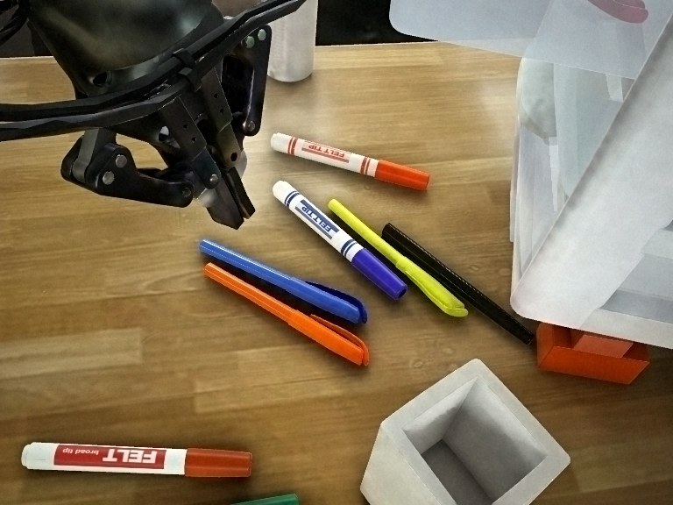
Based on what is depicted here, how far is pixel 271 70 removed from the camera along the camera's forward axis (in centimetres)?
60.7

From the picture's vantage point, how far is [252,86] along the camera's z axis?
0.342m

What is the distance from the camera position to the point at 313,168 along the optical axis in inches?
21.55

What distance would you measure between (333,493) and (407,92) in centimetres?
38.3

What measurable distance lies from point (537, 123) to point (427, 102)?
22.4cm

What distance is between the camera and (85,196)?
20.04 inches

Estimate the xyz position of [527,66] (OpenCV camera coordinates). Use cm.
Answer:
(12.8, -12.5, 43.7)

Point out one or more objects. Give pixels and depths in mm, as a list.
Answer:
- black marker (458, 283): 472 mm
- red capped white marker (78, 455): 372 mm
- red toy block (615, 352): 414 mm
- orange capped white marker (301, 150): 543 mm

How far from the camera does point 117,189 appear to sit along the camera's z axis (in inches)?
11.56

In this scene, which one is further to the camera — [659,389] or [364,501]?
[659,389]

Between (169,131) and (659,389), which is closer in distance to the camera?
(169,131)

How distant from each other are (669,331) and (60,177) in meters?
0.451

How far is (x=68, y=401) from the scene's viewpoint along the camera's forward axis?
0.407 metres

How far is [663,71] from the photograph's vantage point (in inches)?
10.31

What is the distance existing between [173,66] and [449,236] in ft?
1.056

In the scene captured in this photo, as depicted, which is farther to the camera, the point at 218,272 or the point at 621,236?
the point at 218,272

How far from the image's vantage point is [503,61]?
0.661 m

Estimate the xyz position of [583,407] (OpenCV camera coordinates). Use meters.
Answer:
(0.164, 0.103, 0.432)
